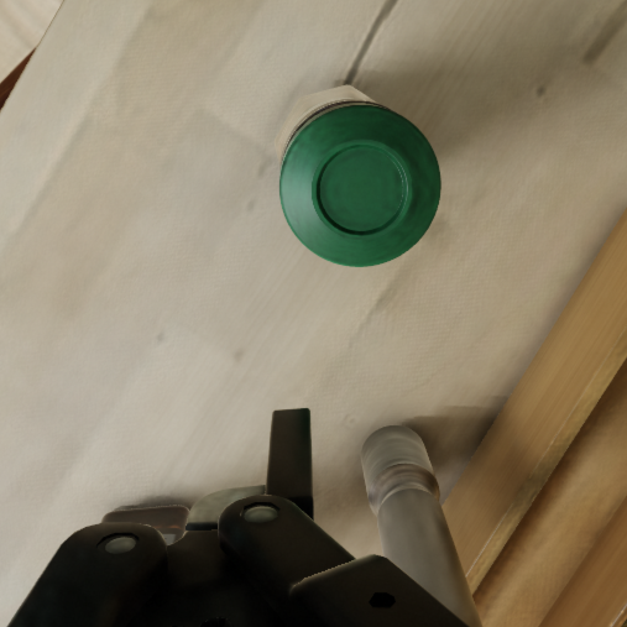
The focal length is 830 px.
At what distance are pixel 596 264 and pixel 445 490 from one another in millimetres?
116

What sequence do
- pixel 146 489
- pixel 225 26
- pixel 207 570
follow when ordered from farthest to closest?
pixel 146 489
pixel 225 26
pixel 207 570

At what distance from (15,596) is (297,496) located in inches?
11.54

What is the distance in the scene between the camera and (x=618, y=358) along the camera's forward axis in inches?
11.43

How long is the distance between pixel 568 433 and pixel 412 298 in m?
0.08

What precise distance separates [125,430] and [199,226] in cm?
9.3

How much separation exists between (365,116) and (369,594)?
138 millimetres

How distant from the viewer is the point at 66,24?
0.30m

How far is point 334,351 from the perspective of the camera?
34.2 centimetres

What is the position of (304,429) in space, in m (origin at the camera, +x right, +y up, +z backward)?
(-0.002, -0.021, -0.148)

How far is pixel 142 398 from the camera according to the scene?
1.134 ft

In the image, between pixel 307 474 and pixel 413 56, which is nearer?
pixel 307 474

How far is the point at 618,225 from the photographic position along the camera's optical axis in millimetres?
326

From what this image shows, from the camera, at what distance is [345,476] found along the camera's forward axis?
35.9 centimetres

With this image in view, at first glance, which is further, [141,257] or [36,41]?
[36,41]

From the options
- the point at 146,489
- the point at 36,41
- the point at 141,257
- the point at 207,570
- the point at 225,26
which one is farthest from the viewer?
the point at 36,41

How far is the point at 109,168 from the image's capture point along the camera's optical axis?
31.8cm

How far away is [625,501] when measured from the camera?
13.95 inches

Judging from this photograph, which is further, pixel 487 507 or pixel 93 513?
pixel 93 513

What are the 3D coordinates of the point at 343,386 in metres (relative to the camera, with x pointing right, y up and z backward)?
(0.012, -0.030, -0.347)

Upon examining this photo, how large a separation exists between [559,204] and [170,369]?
170mm

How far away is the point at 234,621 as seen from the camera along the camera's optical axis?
0.368 ft

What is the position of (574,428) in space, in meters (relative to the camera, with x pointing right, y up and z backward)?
(0.094, -0.041, -0.298)
